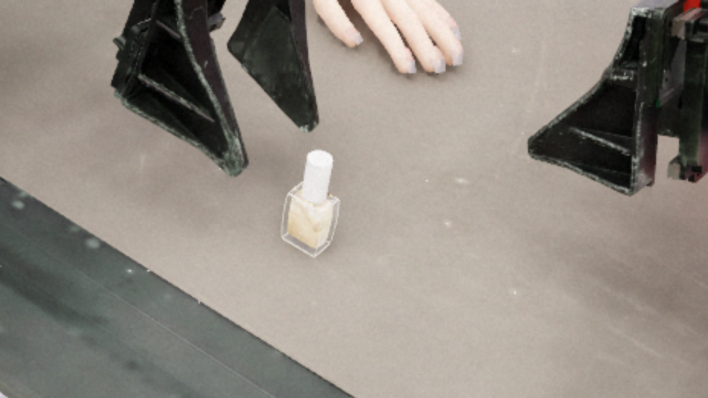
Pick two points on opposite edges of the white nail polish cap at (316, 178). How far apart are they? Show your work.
Actual span ≈ 3.1 cm
Endpoints: (313, 202), (321, 151)
Span in the image = √((321 - 313)² + (202 - 151)²) = 52 px
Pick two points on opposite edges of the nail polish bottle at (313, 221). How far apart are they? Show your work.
Actual span ≈ 3.4 cm
Endpoints: (284, 209), (334, 230)
Span in the image = √((334 - 284)² + (230 - 209)²) = 54 px
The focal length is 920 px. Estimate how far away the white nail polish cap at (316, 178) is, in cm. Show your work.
Depth = focal length × actual span / span in the image = 920 × 3.1 / 52 = 54.8 cm
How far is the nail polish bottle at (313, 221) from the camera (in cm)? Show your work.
Depth = focal length × actual span / span in the image = 920 × 3.4 / 54 = 57.9 cm
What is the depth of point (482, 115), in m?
0.710
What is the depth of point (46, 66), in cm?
66.8
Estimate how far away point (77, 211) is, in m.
0.563
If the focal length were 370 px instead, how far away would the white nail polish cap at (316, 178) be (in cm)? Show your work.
Depth = focal length × actual span / span in the image = 370 × 3.1 / 52 = 22.1 cm
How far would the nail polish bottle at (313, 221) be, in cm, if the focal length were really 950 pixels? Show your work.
Depth = focal length × actual span / span in the image = 950 × 3.4 / 54 = 59.8 cm
